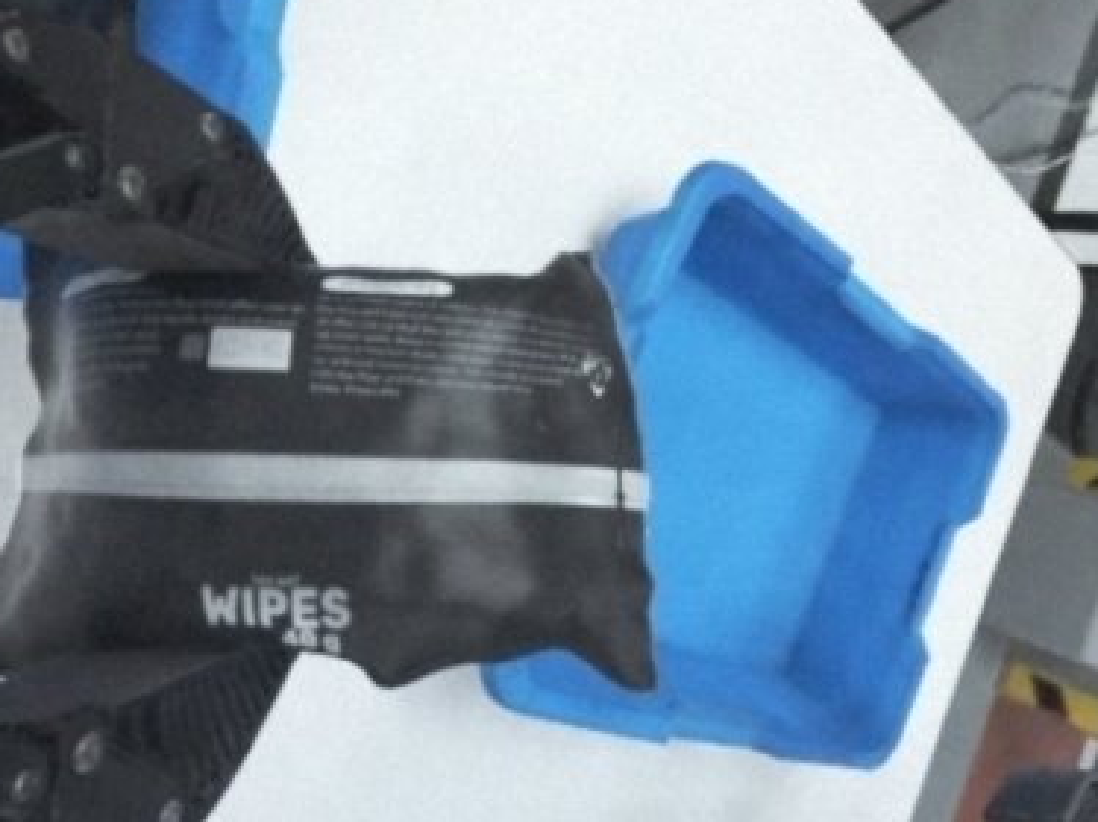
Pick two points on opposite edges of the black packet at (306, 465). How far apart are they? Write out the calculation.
Physical span ≈ 12.4 cm
Edge pixels: (18, 462), (645, 470)
Span in the image = √((645 - 18)² + (470 - 462)²) = 627 px
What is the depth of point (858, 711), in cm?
51.9
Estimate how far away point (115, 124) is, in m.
0.118
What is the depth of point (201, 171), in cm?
13.8
